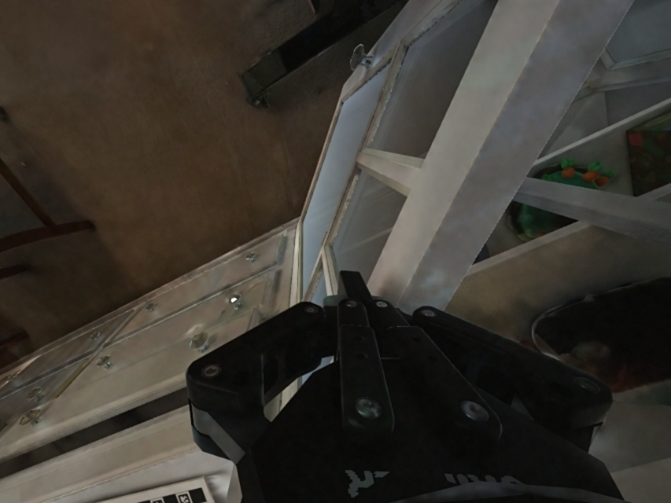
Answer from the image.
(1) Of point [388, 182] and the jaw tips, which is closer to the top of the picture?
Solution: point [388, 182]
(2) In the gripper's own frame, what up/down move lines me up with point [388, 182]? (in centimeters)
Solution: 5.3 centimeters up
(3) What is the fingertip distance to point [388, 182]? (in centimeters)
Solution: 10.3 centimeters
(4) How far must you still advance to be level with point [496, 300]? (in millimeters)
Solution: 264 millimeters
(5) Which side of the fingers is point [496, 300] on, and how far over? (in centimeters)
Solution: 29.7 centimeters to the right
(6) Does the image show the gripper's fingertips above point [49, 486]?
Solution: yes
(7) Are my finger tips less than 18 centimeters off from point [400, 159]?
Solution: yes
